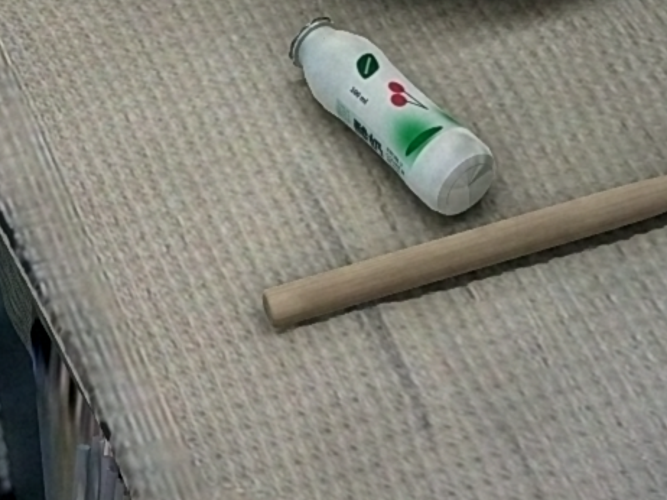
camera depth of the surface at column 195, row 110: 1045 millimetres.
depth to the wooden drumstick seen at column 650, row 195: 984 millimetres.
the surface at column 410, row 174 distance from lens: 988 millimetres.
sensor-to-surface at column 589, row 130 distance: 1032 millimetres.
